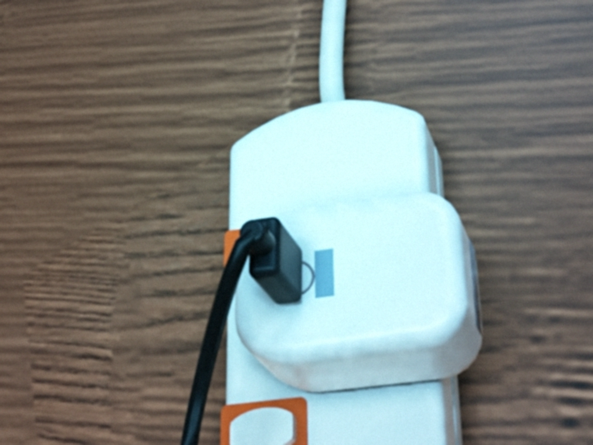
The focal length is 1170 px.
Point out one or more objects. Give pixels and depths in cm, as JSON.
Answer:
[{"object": "big usb plug", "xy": [280, 279], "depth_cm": 27.8}, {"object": "black charging cable", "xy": [212, 349], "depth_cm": 27.7}]

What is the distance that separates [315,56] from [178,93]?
5.0cm

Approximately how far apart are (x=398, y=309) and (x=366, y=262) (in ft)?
0.051

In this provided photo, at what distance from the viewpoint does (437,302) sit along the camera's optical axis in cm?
28.1

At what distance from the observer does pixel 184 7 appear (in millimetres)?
426

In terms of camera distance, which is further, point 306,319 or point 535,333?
point 535,333

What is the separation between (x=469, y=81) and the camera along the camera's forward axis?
14.80 inches

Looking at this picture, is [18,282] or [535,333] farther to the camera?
[18,282]

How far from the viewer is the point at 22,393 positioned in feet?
1.237

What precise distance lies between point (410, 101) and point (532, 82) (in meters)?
0.039

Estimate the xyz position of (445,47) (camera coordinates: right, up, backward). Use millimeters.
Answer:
(49, 57, -384)

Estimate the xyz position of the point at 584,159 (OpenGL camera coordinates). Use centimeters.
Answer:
(8.7, 1.9, -35.2)

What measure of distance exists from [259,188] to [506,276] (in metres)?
0.077

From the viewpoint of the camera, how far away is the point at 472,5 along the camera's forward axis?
388 mm

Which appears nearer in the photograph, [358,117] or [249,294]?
[249,294]

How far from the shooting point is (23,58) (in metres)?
0.440

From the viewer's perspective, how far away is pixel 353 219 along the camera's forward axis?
0.297 metres

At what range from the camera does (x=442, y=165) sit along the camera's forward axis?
0.366 meters
